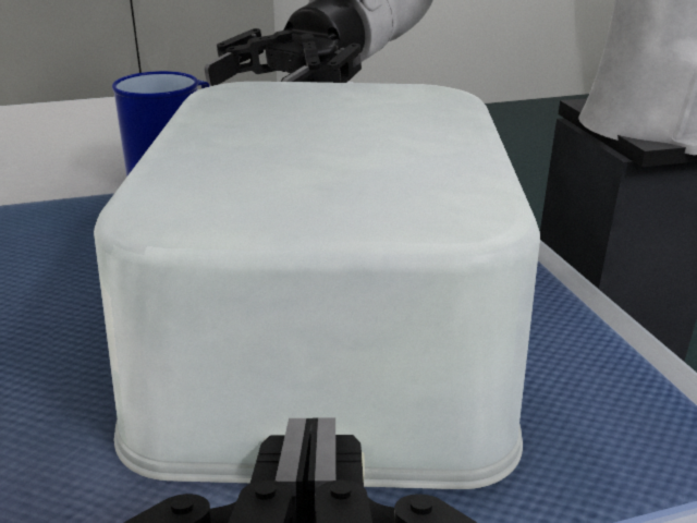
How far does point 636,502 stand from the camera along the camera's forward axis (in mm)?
324

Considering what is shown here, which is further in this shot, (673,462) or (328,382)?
(673,462)

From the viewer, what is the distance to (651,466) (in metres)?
0.342

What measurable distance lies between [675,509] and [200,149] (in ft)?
0.906

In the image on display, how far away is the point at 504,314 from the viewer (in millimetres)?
295

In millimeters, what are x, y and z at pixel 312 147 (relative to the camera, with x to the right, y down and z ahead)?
(-19, -58, 375)

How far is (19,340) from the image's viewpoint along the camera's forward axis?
1.394 ft

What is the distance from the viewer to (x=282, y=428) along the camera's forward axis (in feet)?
1.046

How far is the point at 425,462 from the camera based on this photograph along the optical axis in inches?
12.82

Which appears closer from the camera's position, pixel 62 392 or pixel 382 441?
pixel 382 441

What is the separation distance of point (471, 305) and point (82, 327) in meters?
0.255

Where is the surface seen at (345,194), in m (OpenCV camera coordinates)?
(-0.001, -0.029, 0.325)

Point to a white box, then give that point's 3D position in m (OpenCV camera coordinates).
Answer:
(415, 247), at (0.026, -0.005, 0.283)

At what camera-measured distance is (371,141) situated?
1.260 ft

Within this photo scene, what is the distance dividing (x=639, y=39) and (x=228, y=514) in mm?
694

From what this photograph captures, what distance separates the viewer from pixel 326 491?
171 mm

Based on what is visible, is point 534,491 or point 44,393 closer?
point 534,491

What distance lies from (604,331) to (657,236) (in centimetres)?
40.6
